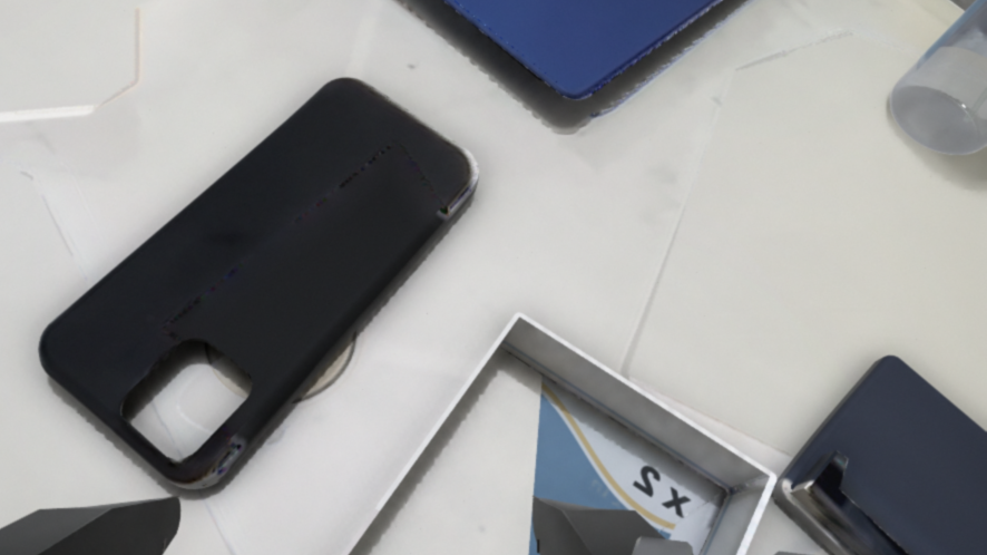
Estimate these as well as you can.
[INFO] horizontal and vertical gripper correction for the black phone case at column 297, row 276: 2.6 centimeters left; 5.2 centimeters up
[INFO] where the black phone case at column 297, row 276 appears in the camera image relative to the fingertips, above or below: above
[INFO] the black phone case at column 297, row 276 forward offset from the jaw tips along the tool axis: 7.6 centimeters
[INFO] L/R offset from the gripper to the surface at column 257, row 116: 5.0 centimeters left
